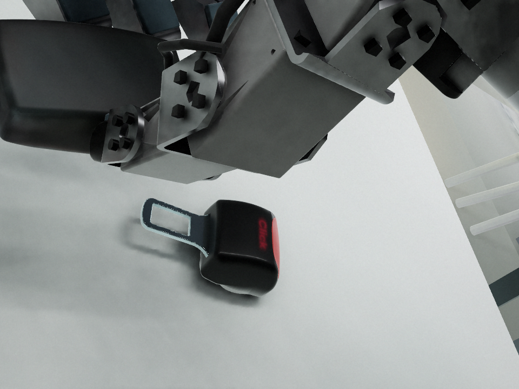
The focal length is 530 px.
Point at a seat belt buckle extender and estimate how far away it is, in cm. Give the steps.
Pixel: (241, 232)
Opposite edges: (156, 233), (279, 254)
Size in pixels = sqrt((279 - 156)^2 + (254 - 233)^2) = 125 px
Physical size: about 7.3 cm
Distance = focal length * physical size / size in pixels = 530 * 7.3 / 125 = 31.0 cm
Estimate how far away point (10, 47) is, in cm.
19.4
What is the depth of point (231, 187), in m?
0.373
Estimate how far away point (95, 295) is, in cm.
26.2
